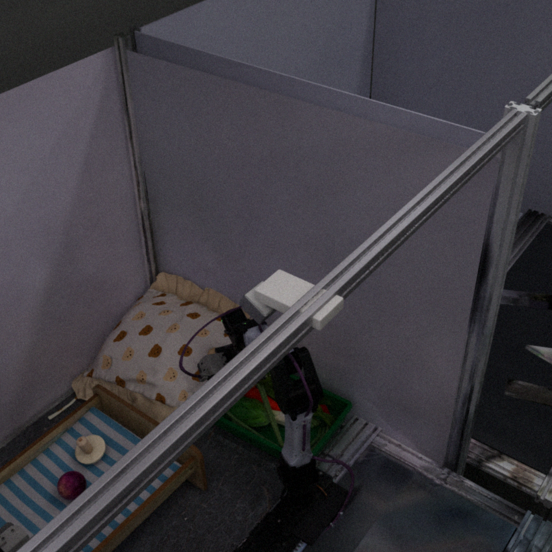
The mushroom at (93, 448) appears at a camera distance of 6.2 ft.
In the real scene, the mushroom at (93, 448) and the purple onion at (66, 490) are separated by 0.5 ft, point to point.
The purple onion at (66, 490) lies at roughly 5.8 ft from the camera.
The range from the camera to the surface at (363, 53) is 9.5 ft.
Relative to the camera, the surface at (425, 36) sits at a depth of 9.1 ft.
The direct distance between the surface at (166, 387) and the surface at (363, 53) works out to 5.2 ft.
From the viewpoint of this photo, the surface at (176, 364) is 6.7 ft away.
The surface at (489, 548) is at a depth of 5.8 ft.
